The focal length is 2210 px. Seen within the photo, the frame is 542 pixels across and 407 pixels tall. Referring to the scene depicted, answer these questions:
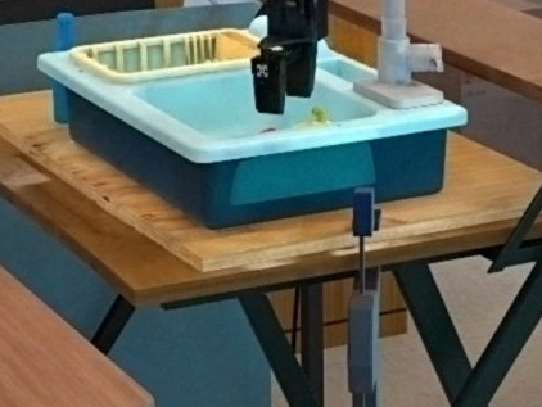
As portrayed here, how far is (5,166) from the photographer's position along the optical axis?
83.25 inches

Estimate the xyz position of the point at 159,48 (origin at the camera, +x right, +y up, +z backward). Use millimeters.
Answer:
(-109, 153, -2175)

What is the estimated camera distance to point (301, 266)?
1.831 m

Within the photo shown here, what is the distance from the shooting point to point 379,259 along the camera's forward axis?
1863mm

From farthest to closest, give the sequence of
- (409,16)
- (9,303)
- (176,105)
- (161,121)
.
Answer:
(409,16) → (176,105) → (161,121) → (9,303)

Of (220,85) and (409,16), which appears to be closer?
(220,85)

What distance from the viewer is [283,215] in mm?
1894

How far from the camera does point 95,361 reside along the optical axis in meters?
1.653

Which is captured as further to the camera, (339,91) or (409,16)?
(409,16)

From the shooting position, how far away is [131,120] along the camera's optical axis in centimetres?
193.5

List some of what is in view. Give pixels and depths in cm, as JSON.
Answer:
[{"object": "gray faucet spout", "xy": [397, 49], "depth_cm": 196.6}, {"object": "yellow dish rack", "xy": [230, 53], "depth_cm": 216.0}]

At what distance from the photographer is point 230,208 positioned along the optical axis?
1.869 metres

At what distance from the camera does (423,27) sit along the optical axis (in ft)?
7.380

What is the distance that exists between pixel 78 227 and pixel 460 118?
1.132 feet

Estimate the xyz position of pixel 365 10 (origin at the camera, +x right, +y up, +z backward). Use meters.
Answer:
(0.099, 0.203, -2.329)

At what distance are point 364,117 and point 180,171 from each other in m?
0.175

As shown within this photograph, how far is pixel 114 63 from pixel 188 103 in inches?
5.35

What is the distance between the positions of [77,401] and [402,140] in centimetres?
47.0
